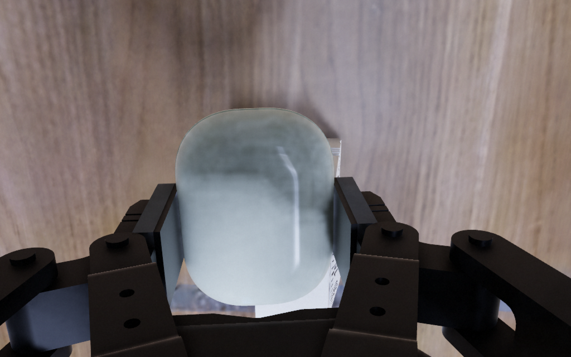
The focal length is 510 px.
Measure how much further back the spot at (522, 245) is relative to the spot at (440, 302). [inches] Round it. Answer in a sentence. -> The depth of the spot at (522, 245) minus the depth of the spot at (440, 302) comes out to 8 in.
Checking: how far is the small white case near (237, 188) from my camera right now? [inches] Round it. Use a full sentence. -> Along the camera's viewing axis, the small white case near (237, 188) is 5 in out.
The spot at (124, 294): more than 2.3 in from the lens or not? (Y/N) -> Y
Let me check the distance from the spot at (568, 102) to the small white case near (237, 188). [inches] Round it. Use a full sentence. -> The distance separating the spot at (568, 102) and the small white case near (237, 188) is roughly 9 in.
closest to cam between the spot at (556, 115) and the spot at (208, 347)? Use a full sentence. -> Out of the spot at (556, 115) and the spot at (208, 347), closest to the camera is the spot at (208, 347).
